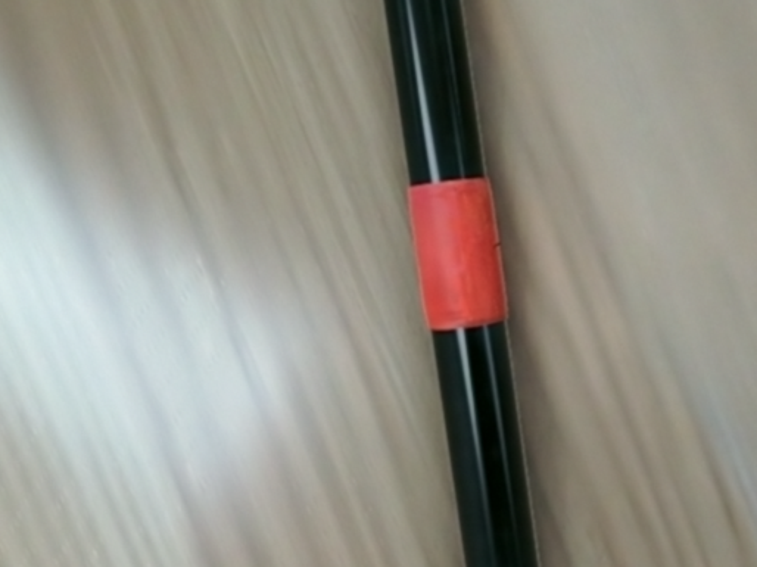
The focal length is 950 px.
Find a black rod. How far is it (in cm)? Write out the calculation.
Pixel: (482, 376)
Opposite edges: (425, 316), (506, 304)
Span in pixels = √((506 − 425)² + (316 − 304)²) = 82 px
Actual span ≈ 1.2 cm
Distance from the camera = focal length × actual span ÷ span in pixels = 950 × 1.2 ÷ 82 = 13.9 cm
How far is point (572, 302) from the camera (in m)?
0.146
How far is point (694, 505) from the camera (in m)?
0.146
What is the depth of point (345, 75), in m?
0.147
